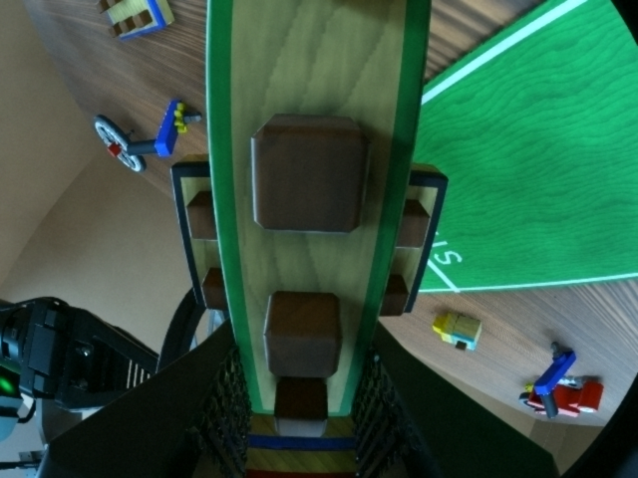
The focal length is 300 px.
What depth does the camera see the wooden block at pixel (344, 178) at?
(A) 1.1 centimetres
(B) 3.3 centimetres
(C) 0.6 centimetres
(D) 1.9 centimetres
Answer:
B
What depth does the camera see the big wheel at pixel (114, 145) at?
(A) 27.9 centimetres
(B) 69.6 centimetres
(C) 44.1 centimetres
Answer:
C
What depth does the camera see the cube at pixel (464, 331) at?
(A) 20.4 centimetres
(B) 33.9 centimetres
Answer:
B
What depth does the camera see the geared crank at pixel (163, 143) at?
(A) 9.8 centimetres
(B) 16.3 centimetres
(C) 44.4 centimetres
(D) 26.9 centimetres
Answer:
D
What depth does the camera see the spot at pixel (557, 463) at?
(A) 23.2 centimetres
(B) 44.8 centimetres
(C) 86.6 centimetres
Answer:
B
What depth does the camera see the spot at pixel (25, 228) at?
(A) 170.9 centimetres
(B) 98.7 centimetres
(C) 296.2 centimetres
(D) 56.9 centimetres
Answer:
D
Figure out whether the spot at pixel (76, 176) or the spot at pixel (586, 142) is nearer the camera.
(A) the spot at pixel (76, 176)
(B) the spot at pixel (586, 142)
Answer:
B
